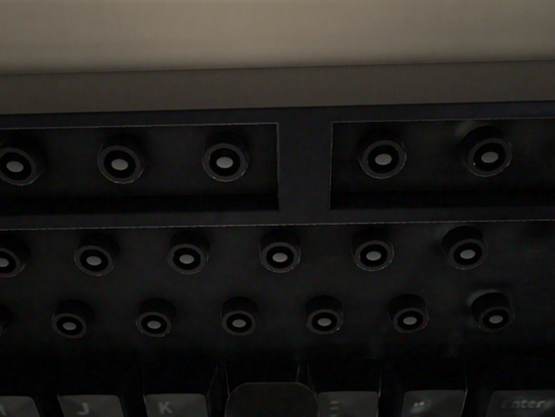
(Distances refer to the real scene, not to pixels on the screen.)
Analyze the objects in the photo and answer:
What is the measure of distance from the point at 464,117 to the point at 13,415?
0.118 meters

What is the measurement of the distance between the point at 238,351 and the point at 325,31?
0.079 m

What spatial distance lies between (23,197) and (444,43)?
89 millimetres

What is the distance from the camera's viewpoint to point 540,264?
0.124 metres

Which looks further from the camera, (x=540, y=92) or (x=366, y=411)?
(x=366, y=411)

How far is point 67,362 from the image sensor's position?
0.469 ft

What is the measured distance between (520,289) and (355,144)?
0.181 feet

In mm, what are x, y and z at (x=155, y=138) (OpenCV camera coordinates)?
(-23, -13, 106)

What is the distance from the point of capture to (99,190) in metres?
0.113

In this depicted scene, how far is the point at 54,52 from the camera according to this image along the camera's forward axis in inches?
4.45

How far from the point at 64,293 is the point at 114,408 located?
1.12 inches

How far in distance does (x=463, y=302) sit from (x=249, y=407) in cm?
7.3

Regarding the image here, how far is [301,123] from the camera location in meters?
0.097

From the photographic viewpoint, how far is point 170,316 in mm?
129

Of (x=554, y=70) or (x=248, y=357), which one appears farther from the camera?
(x=248, y=357)

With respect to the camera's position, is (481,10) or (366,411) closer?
(481,10)

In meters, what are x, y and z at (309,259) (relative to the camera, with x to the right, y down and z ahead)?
(0.007, 0.011, 0.123)

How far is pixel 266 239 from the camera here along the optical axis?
0.384 ft

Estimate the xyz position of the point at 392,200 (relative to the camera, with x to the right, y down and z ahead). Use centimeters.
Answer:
(2.2, -0.2, 11.0)

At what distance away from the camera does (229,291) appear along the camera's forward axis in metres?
0.129

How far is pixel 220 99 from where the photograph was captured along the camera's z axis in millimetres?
100
